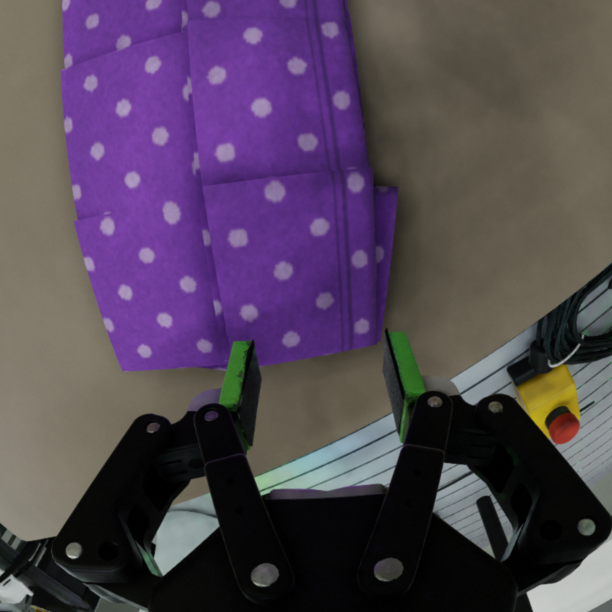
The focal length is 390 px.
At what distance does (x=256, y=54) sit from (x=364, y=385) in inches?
7.90

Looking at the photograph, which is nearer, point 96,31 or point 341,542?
point 341,542

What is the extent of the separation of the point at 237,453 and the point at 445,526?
0.058 m

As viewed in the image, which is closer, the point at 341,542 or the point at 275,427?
the point at 341,542

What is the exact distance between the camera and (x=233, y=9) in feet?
0.456

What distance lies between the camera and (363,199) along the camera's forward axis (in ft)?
0.551

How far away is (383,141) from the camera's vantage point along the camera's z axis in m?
0.182

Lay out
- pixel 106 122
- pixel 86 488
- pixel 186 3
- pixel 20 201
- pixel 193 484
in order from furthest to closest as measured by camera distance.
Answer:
pixel 86 488
pixel 193 484
pixel 20 201
pixel 106 122
pixel 186 3

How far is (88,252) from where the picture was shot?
18.1 cm

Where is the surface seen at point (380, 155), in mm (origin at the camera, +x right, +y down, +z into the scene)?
(38, -76, 186)

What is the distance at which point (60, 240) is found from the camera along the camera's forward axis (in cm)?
21.1

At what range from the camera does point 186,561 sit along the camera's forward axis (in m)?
0.079

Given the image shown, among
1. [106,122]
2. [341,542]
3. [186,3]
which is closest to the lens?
[341,542]

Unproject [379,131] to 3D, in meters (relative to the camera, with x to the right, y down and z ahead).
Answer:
(0.037, -0.087, 0.180)

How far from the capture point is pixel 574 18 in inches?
5.60

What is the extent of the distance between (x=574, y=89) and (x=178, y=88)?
0.216 meters

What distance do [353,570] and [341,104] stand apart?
0.169 m

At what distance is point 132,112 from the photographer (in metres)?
0.157

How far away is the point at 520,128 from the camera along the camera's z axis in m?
0.175

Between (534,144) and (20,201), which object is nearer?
(534,144)

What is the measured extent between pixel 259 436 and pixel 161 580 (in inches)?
7.83

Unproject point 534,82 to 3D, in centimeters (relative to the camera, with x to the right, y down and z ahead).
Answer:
(12.7, -11.7, 16.3)

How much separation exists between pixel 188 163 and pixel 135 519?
147mm
